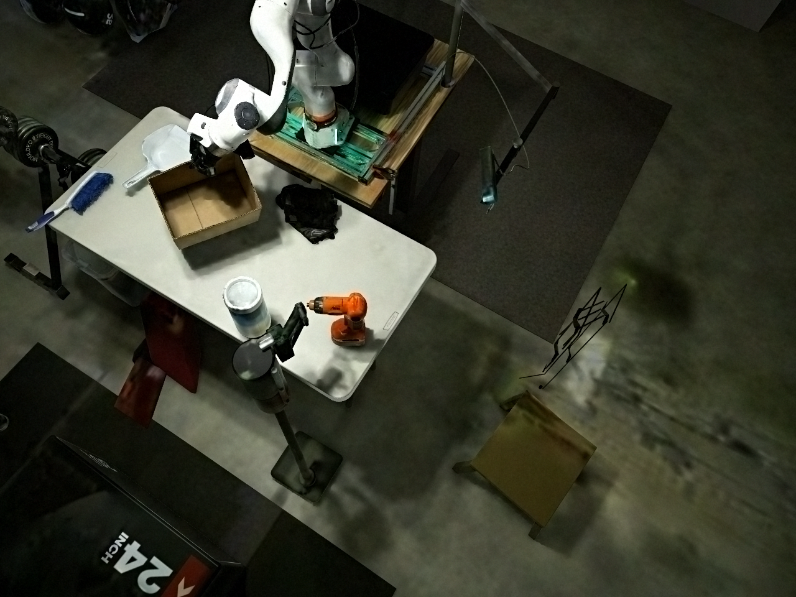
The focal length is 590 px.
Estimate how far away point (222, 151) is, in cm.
159.0
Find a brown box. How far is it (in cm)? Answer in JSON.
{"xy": [193, 222], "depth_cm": 192.2}
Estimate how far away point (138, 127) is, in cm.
216.6
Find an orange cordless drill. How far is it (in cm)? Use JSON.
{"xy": [351, 320], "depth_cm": 166.0}
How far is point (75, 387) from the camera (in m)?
2.601
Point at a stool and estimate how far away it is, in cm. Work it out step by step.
Pixel: (518, 454)
Endpoints: (492, 433), (566, 494)
Span in pixels = √((566 − 492)² + (494 − 433)²) = 96 px
Actual span ≈ 35.4 cm
Depth = focal length × actual span ÷ span in pixels = 590 × 35.4 ÷ 96 = 217.6 cm
